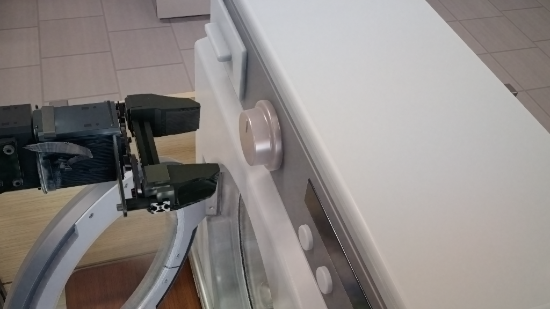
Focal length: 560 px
[request] How far back from the lens is the washing machine dial at (263, 129), in millimetres?
[reply] 368 mm.
[request] Depth estimate for the point at (156, 196), please. Report lengths in millimetres.
[reply] 341 mm.
[request] Which of the point at (516, 263) and the washing machine soap drawer at (231, 59) is at the greater distance from the camera?
[reply] The washing machine soap drawer at (231, 59).
[request] The point at (434, 151) is it farther from camera than the point at (60, 245)? Return a boolean.
[reply] False
[request] How far is the point at (368, 60) from where the picture was taken, in millimetres?
[reply] 370 mm.
